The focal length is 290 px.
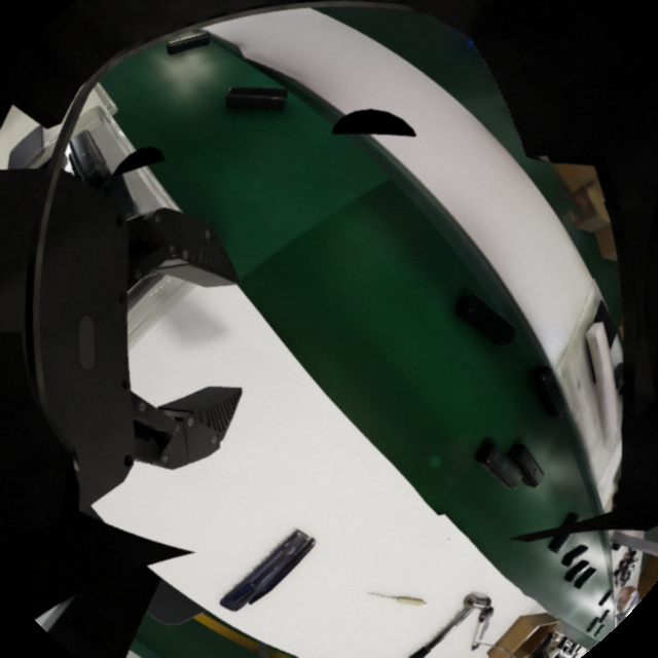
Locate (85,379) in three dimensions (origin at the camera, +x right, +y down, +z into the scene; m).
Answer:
(-0.059, 0.012, 0.051)

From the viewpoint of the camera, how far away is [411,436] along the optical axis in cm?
32.7

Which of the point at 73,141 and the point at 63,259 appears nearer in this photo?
the point at 63,259

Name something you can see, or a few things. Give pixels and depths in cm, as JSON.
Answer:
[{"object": "long dark casing", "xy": [284, 552], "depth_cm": 25.3}, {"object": "black elongated block", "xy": [256, 97], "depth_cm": 32.2}, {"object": "black rectangular block", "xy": [491, 323], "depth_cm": 33.8}]

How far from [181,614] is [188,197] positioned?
1.154 m

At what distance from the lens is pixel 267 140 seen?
346mm

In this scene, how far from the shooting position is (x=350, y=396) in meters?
0.318

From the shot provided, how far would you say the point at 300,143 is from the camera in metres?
0.356

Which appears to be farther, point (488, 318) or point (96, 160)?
point (488, 318)

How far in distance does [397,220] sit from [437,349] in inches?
7.18

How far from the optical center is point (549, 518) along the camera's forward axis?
36.4 cm

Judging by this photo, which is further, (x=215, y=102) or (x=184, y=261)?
(x=215, y=102)

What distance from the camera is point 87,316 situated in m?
0.053

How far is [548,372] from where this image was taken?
1.166 ft

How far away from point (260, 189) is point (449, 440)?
413 millimetres

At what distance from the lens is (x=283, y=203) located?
336 millimetres

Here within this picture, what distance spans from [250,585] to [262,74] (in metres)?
0.787

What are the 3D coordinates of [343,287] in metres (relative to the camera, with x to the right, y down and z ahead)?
(0.018, -0.049, 0.336)
